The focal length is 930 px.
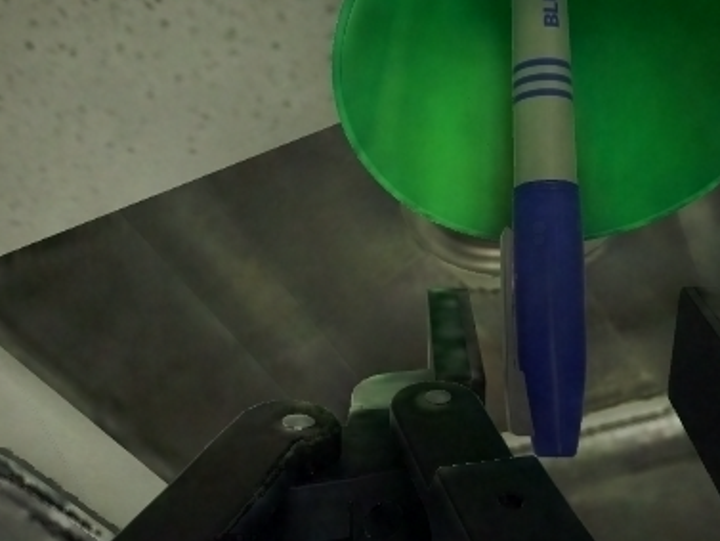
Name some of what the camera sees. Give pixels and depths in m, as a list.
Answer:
- pen (543, 157): 0.172 m

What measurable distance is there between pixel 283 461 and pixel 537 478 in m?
0.030

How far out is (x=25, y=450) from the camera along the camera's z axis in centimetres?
38.4

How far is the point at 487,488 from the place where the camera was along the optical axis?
0.317 feet

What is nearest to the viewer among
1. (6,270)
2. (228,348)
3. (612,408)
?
(6,270)

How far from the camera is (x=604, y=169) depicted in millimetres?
189

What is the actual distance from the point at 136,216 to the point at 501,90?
10.38 inches

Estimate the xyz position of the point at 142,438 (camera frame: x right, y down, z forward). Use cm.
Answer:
(-9.1, 7.1, 39.4)

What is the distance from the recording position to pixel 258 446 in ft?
0.368

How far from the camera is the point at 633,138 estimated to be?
0.189 meters

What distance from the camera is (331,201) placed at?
1.575 ft

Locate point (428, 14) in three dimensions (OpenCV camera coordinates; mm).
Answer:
(15, -57, 209)

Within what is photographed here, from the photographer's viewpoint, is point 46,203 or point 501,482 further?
point 46,203

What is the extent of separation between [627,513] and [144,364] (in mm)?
305

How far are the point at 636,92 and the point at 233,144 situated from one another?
119mm

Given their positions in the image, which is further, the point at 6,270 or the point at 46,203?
the point at 6,270

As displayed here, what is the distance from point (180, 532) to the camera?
0.321ft

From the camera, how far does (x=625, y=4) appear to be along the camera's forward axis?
8.11 inches
